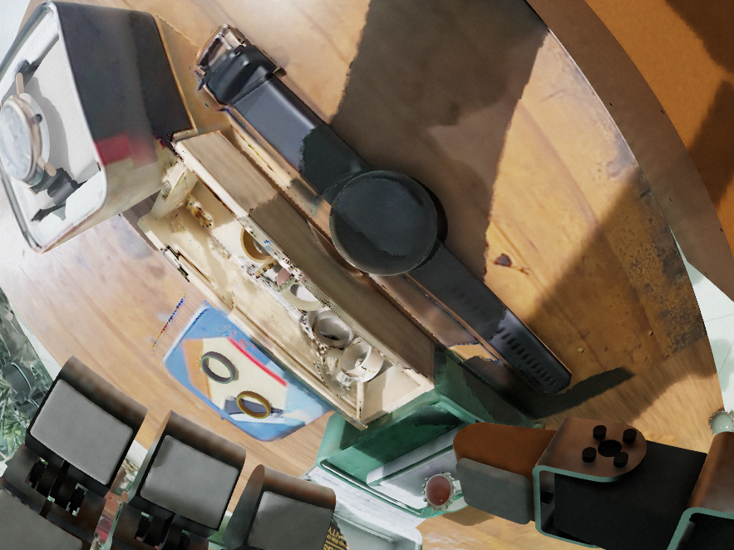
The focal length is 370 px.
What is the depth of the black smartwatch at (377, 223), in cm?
16.0
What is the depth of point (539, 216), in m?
0.155
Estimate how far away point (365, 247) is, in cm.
15.7
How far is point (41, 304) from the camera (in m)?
0.238
